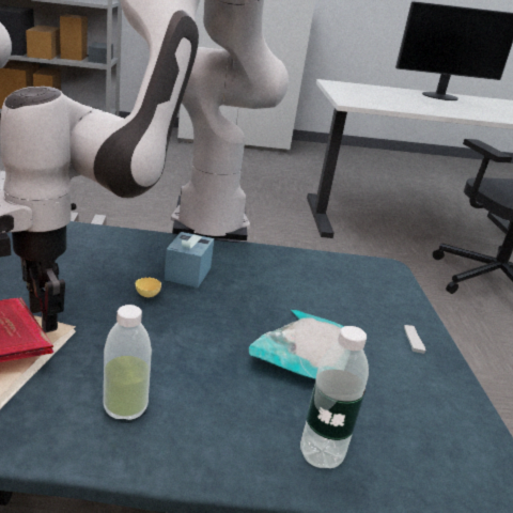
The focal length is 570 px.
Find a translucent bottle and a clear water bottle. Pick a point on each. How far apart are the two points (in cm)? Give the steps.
Translucent bottle: at (134, 358), depth ≈ 71.1 cm
Clear water bottle: at (340, 390), depth ≈ 65.5 cm
Offset in the image plane ≈ 24.7 cm
Depth offset = 71.1 - 65.5 = 5.6 cm
Straight-line distance = sqrt(offset in the image plane^2 + depth offset^2) = sqrt(24.7^2 + 5.6^2) = 25.3 cm
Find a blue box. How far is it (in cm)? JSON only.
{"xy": [186, 269], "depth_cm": 107.6}
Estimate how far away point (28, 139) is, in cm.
70.4
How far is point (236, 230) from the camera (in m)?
1.303
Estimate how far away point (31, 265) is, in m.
0.832
